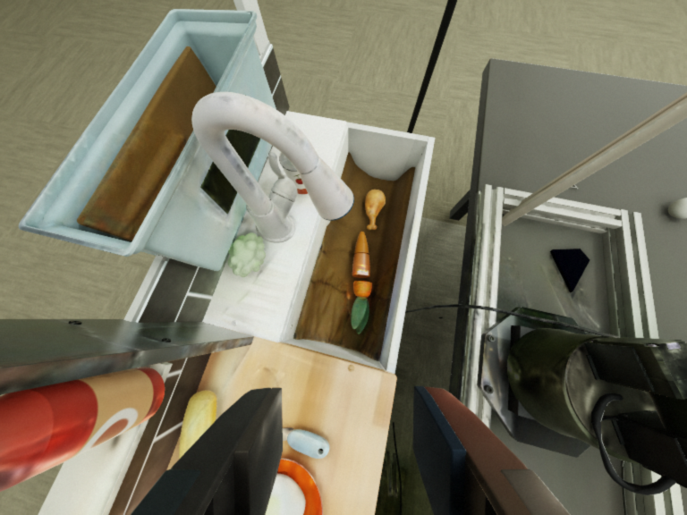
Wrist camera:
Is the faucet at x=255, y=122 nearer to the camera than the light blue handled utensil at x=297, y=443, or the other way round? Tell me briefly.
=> Going with the faucet.
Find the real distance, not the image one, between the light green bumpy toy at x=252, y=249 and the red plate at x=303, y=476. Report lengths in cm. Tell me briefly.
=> roughly 26.4 cm
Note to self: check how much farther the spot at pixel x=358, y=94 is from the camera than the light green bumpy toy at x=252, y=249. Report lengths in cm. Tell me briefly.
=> Roughly 86.6 cm farther from the camera.
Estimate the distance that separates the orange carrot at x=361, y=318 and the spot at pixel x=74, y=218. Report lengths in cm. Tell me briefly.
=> roughly 36.0 cm
